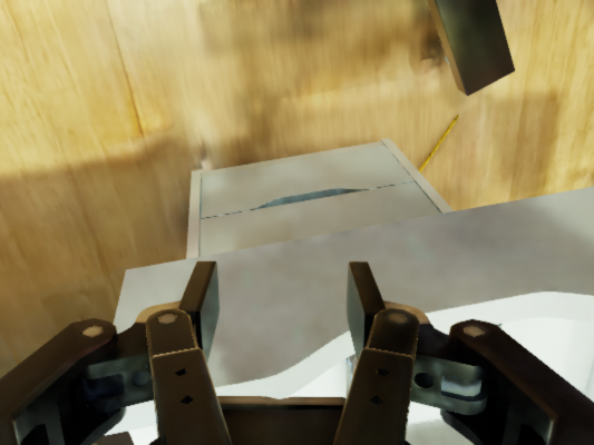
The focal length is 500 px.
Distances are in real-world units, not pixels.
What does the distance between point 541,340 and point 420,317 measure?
0.846 ft

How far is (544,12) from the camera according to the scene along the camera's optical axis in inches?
33.03

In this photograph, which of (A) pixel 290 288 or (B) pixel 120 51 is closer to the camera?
(A) pixel 290 288

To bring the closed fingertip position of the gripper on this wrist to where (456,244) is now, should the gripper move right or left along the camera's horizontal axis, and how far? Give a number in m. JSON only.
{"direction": "right", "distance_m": 0.092}

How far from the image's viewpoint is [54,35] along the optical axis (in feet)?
2.426

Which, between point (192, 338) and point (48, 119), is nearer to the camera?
point (192, 338)

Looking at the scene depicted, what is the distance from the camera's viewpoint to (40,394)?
0.104 meters

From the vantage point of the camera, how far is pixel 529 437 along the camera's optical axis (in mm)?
112

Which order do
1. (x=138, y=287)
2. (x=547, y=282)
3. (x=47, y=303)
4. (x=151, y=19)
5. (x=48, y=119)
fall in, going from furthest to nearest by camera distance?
(x=47, y=303), (x=48, y=119), (x=151, y=19), (x=138, y=287), (x=547, y=282)

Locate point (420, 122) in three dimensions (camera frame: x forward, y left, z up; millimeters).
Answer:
(906, -223, 181)

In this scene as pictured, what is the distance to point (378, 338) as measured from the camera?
123mm

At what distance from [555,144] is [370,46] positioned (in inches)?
16.87

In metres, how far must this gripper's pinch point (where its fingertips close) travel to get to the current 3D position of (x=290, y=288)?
0.077

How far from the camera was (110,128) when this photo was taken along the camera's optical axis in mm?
824

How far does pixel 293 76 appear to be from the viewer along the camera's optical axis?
827mm

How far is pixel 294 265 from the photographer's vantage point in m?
0.273

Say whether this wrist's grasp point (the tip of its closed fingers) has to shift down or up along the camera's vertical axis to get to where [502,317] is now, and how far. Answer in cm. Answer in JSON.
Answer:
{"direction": "down", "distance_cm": 2.3}

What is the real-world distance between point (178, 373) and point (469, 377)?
0.235 feet

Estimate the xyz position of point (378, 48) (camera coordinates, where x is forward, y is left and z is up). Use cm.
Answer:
(82.6, -13.4, 28.9)

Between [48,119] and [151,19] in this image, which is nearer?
[151,19]

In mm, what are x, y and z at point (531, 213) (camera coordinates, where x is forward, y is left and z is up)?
(292, -136, 6)

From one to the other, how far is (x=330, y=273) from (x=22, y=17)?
705 mm

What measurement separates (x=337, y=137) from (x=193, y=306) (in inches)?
30.71

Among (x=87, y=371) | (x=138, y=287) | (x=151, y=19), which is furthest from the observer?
(x=151, y=19)

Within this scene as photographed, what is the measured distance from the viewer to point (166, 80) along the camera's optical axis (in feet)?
2.621

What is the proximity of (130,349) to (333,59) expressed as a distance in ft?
2.515

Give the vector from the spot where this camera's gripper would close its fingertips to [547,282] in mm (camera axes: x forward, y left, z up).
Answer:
(59, -125, -6)
